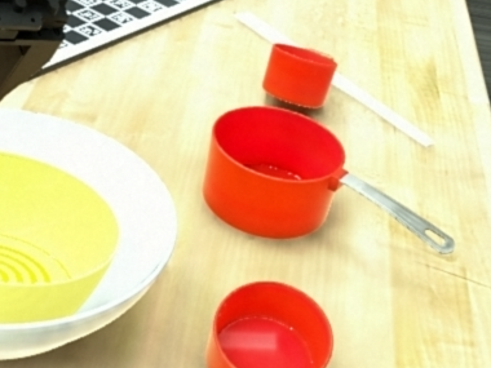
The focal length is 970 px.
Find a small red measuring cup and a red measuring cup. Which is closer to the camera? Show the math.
Small red measuring cup: at (312, 79), depth ≈ 72.7 cm
Red measuring cup: at (244, 351), depth ≈ 51.3 cm
Depths: 51.3 < 72.7
Answer: red measuring cup
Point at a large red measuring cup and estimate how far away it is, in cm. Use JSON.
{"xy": [266, 146], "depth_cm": 67.0}
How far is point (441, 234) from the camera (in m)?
0.59
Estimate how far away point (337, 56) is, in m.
0.85
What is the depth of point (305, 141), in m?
0.66
